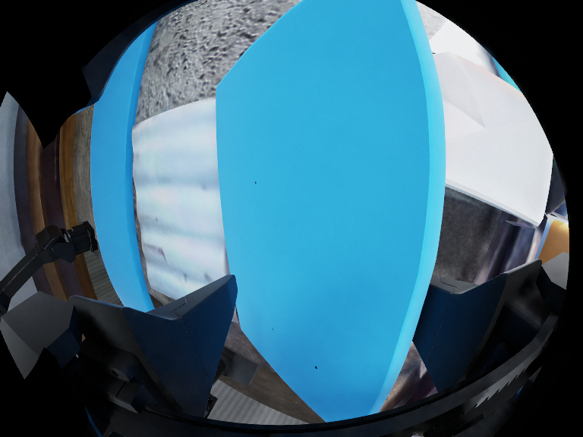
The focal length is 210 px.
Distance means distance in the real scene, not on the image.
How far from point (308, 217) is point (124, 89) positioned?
1.195 feet

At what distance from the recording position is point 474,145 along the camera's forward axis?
0.086m

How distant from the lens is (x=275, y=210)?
11.6 cm

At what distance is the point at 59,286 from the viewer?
37.3 centimetres

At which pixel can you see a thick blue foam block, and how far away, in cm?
(322, 133), 7.8 cm

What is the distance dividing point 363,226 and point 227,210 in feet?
0.464

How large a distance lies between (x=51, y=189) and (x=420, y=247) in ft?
2.775

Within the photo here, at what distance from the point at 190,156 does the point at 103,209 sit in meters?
0.271

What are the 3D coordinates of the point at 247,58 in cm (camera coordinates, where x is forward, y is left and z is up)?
(11.6, 3.0, 11.0)

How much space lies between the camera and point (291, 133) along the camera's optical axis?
0.306 ft

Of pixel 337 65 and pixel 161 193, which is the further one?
pixel 161 193

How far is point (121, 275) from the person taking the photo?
13.01 inches

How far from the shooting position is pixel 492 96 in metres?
0.073

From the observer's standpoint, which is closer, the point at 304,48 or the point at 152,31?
the point at 304,48

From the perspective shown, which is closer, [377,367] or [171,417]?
[171,417]

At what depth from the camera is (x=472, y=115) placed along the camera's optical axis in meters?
0.084

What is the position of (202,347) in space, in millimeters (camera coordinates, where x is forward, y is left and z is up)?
(64, 33, -47)

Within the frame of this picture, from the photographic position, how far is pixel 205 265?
0.237m
